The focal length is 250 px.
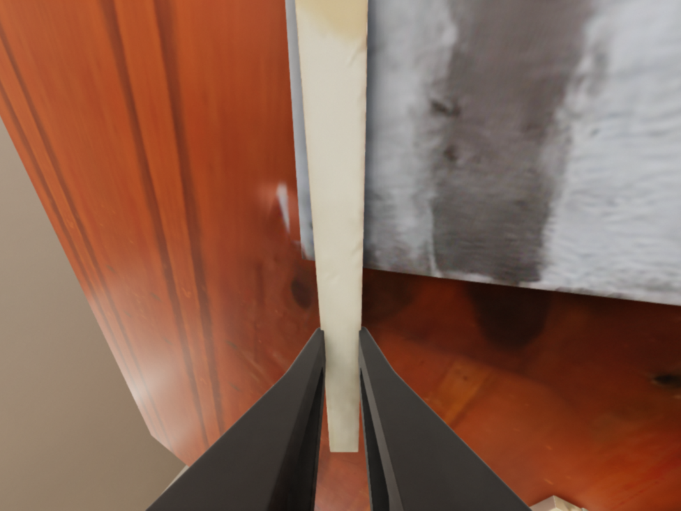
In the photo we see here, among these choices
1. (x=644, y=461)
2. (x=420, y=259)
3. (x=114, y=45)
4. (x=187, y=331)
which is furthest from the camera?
(x=187, y=331)

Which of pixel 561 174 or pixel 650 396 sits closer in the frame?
pixel 561 174

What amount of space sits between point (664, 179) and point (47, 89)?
13.61 inches

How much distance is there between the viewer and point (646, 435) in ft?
0.348

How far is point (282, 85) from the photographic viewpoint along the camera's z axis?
11.5cm

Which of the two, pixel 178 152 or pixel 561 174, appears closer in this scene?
pixel 561 174

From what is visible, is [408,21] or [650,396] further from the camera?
[650,396]

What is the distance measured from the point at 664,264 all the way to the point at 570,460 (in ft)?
0.436

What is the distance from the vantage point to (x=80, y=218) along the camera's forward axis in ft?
0.894

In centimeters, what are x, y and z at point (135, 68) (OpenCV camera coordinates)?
(-11.9, -10.9, 15.0)

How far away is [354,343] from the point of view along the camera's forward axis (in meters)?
0.102

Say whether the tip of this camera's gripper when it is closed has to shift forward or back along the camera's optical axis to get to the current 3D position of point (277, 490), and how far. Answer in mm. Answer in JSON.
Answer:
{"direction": "back", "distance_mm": 66}

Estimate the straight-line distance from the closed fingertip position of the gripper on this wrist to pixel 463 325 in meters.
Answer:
0.063

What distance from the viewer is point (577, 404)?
4.49 inches

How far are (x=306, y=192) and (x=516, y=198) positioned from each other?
0.219 ft

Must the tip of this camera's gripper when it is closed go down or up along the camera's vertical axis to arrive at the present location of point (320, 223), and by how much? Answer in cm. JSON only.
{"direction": "up", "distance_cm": 4.5}

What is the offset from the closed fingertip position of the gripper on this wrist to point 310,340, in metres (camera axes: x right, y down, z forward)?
(-0.011, -0.005, -0.016)

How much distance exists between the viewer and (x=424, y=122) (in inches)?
2.68

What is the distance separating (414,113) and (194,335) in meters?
0.295

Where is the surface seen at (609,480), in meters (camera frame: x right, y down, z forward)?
(0.135, 0.113, 0.123)

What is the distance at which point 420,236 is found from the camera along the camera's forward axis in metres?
0.082

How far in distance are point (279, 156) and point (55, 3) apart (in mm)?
174

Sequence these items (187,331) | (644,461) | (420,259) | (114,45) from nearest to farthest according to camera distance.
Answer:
(420,259)
(644,461)
(114,45)
(187,331)

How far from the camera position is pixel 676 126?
0.049m

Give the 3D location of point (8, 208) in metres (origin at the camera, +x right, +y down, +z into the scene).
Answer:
(-1.038, -0.147, 0.821)

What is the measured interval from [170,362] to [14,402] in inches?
49.21

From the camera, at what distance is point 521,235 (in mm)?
69
